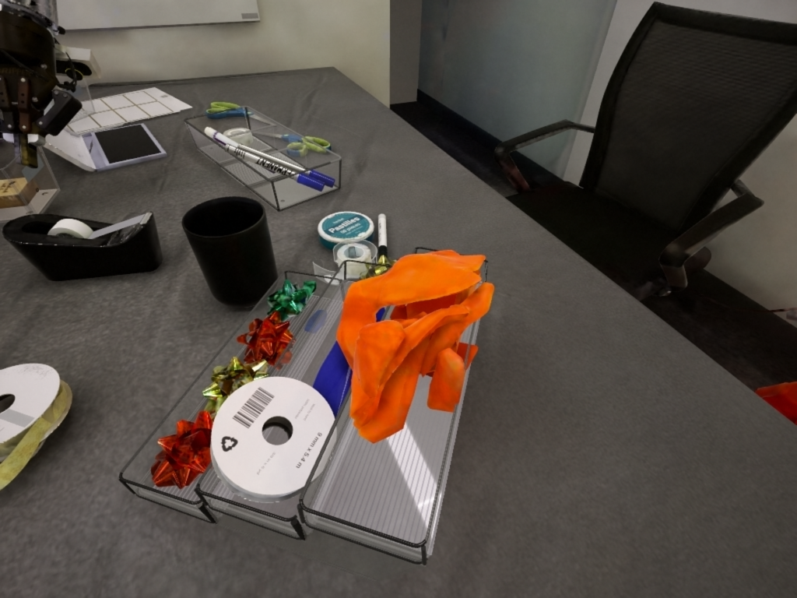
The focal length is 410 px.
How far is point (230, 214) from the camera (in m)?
0.464
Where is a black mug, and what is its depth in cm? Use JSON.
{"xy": [244, 269], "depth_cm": 42.7}
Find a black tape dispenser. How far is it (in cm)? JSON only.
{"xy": [120, 249], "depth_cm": 48.4}
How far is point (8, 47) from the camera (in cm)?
49.2
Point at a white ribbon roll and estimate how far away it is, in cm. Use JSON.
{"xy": [308, 422], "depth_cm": 28.8}
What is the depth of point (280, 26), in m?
1.172
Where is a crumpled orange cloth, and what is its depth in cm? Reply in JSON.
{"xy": [393, 345], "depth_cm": 24.8}
